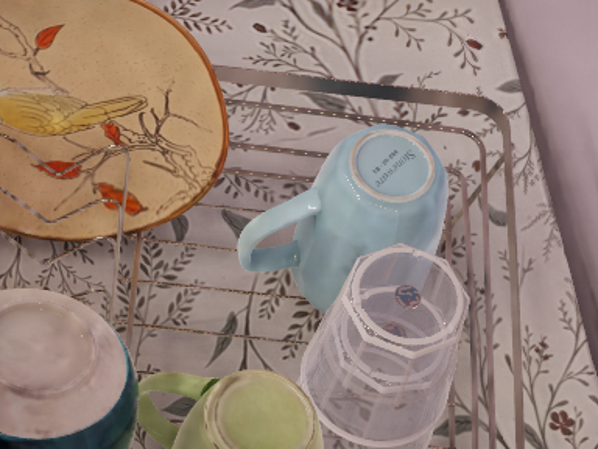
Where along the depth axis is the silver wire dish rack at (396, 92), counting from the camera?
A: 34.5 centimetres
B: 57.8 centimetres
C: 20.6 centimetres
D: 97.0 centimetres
D

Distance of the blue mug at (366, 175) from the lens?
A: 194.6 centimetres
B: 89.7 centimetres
B

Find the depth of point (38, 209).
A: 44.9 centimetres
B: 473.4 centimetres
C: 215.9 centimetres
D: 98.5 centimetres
D

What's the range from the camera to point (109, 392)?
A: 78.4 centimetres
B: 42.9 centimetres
A

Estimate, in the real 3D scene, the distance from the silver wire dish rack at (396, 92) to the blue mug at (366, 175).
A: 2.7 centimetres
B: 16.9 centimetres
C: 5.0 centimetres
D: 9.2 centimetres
D

